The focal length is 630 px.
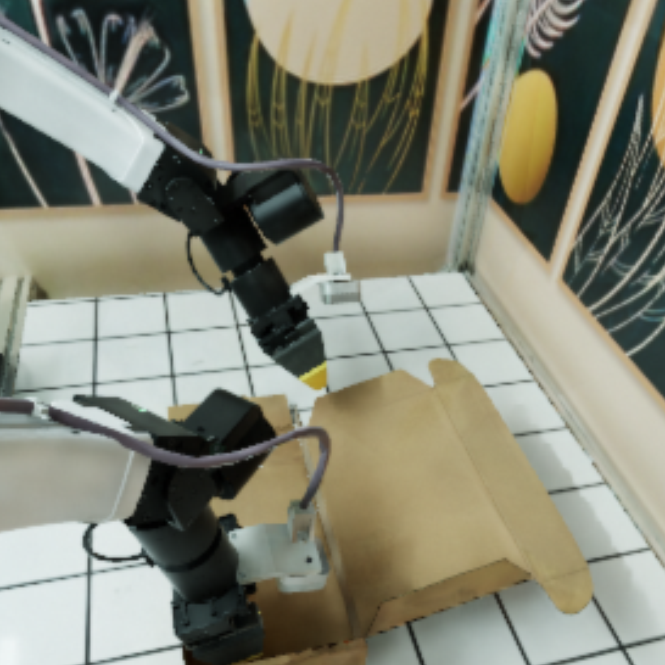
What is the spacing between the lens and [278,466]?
29.13 inches

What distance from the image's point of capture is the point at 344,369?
0.900 metres

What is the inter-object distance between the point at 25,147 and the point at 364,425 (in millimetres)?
626

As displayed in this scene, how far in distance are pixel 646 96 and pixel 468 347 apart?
0.380 metres

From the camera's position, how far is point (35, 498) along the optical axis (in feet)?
0.979

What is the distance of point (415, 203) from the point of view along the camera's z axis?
1134 mm

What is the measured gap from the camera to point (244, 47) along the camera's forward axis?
95.3 centimetres

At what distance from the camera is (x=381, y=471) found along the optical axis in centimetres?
64.9

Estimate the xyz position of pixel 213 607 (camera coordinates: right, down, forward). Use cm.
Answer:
(-9.3, 22.3, 47.0)

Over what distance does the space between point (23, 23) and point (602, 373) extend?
0.846m

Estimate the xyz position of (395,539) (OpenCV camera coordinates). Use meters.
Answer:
(0.064, 0.208, 0.580)

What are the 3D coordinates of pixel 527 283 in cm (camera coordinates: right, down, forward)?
(31.0, -5.8, 100.3)

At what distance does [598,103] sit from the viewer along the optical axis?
2.690 feet

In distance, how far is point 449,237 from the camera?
3.891ft

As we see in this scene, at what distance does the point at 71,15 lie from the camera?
0.894 m
